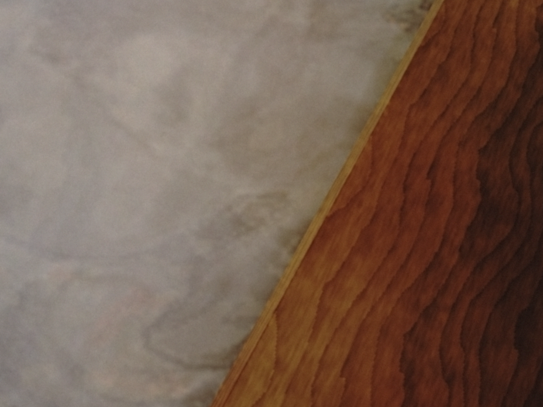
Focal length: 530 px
<question>How far away from the viewer does the spot at pixel [33, 106] sit (cm)?</question>
<answer>about 21.5 centimetres</answer>
<question>In this picture, how far from the camera is the spot at pixel [457, 183] (cm)?</question>
<answer>about 16.2 centimetres</answer>
<question>Could you estimate how far the spot at pixel [155, 161] is from the camera (cm)?</question>
<answer>about 22.3 centimetres</answer>
<question>For this image, is the camera closer to the spot at pixel [322, 355] or not, when compared with the spot at pixel [159, 165]? True or false?</question>
<answer>true</answer>
<question>What's the depth of the spot at pixel [339, 280] in this frame (cm)?</question>
<answer>about 14.6 centimetres</answer>
<question>Along the viewing direction, how far away is the spot at pixel [402, 90] (cm)?</question>
<answer>about 16.7 centimetres</answer>
<question>How far from the spot at pixel [322, 355] is the spot at pixel [402, 90] (cm)?</question>
<answer>about 8.5 centimetres</answer>
